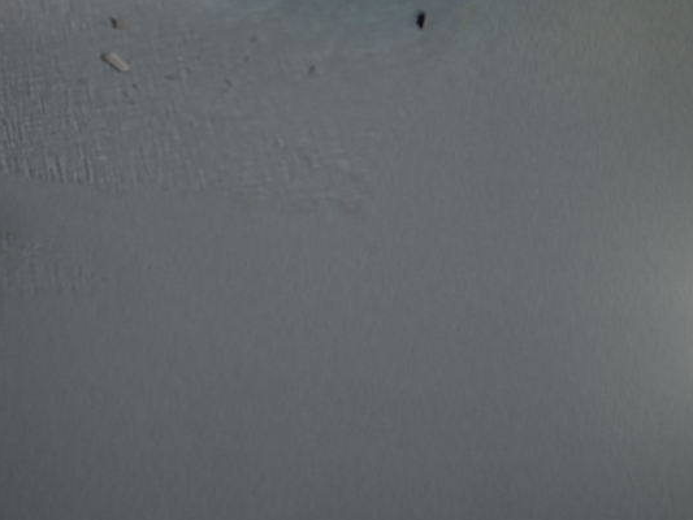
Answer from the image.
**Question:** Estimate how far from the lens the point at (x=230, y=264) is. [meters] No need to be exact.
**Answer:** 0.49 metres

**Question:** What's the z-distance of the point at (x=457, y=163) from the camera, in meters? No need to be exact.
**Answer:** 0.53 metres

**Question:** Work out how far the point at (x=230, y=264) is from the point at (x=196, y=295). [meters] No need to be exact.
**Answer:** 0.02 metres

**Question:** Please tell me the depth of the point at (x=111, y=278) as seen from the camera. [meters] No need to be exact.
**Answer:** 0.48 metres

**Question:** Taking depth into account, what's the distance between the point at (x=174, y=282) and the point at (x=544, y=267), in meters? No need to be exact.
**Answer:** 0.19 metres

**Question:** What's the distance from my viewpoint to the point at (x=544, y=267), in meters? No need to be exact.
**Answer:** 0.51 metres

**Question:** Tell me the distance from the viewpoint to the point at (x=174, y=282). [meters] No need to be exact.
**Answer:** 0.48 metres

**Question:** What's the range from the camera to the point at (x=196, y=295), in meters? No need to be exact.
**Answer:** 0.48 metres

